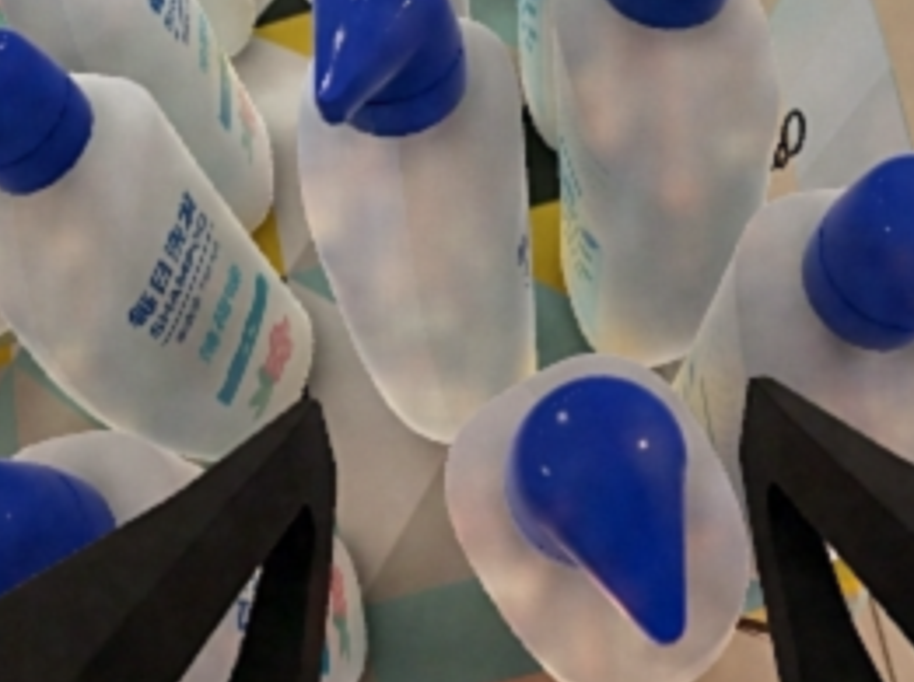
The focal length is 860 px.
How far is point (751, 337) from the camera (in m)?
0.201
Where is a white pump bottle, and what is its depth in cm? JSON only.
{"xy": [383, 19], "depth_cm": 17.2}
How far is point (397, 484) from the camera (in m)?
0.385
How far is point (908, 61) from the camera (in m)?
1.076
